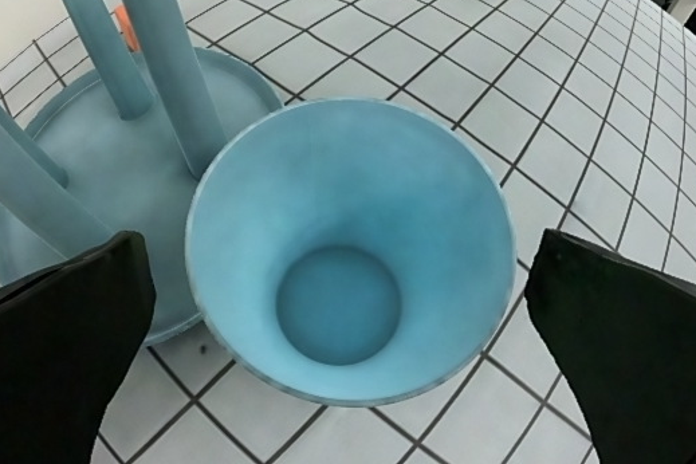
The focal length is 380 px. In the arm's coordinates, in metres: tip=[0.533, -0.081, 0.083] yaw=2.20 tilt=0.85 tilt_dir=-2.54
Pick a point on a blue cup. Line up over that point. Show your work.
Blue cup: pixel (354, 311)
Spot straight below the gripper: (339, 315)
Gap right in the picture ≈ 0.006 m
Gap up in the picture ≈ 0.002 m
Picture right, in the arm's axes = (cos(yaw), sin(yaw)) = (cos(2.20), sin(2.20)) = (-0.589, 0.808)
Picture up, in the arm's axes = (-sin(yaw), cos(yaw)) = (-0.808, -0.589)
Move = gap right * picture right + gap up * picture up = 0.006 * (-0.589, 0.808) + 0.002 * (-0.808, -0.589) = (-0.005, 0.004) m
Goal = tip + move = (0.533, -0.081) + (-0.005, 0.004) = (0.528, -0.077) m
Distance to move = sqrt((-0.005)^2 + 0.004^2) = 0.006 m
Lined up to begin with (within 0.02 m)? 0.006 < 0.02, so yes
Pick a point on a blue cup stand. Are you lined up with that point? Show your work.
Blue cup stand: pixel (122, 132)
Spot straight below the gripper: (339, 315)
Gap right in the picture ≈ -0.122 m
Gap up in the picture ≈ 0.096 m
Picture right, in the arm's axes = (cos(yaw), sin(yaw)) = (cos(2.20), sin(2.20)) = (-0.589, 0.808)
Picture up, in the arm's axes = (-sin(yaw), cos(yaw)) = (-0.808, -0.589)
Move = gap right * picture right + gap up * picture up = -0.122 * (-0.589, 0.808) + 0.096 * (-0.808, -0.589) = (-0.006, -0.155) m
Goal = tip + move = (0.533, -0.081) + (-0.006, -0.155) = (0.527, -0.236) m
Distance to move = sqrt((-0.006)^2 + (-0.155)^2) = 0.155 m
Lined up (within 0.02 m)? 0.155 >= 0.02, so no
